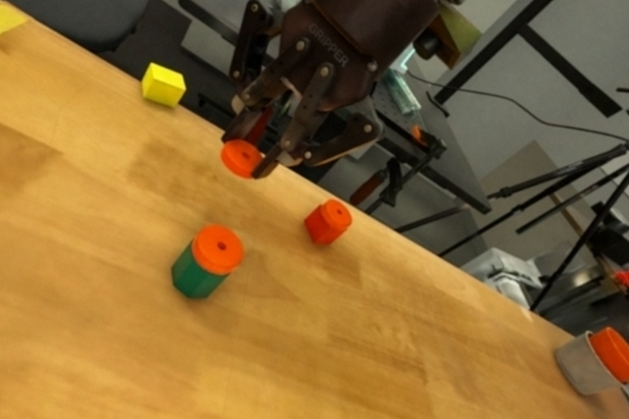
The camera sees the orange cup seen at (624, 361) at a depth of 53.5 cm.
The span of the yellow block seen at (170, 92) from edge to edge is 4.8 cm.
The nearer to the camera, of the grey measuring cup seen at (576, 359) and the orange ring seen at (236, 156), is the orange ring.
